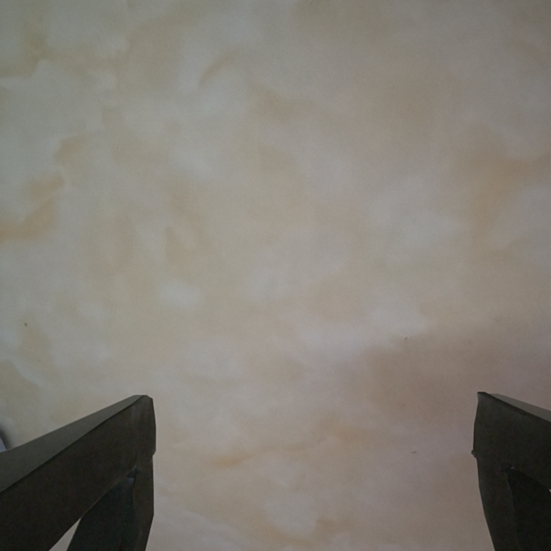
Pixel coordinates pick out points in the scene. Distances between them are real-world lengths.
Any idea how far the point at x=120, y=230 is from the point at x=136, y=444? 11.8 cm.
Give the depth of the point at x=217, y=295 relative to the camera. 19.6 cm.
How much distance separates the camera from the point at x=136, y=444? 8.3 cm.
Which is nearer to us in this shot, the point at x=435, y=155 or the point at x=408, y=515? The point at x=435, y=155.
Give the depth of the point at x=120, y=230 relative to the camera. 18.8 cm.
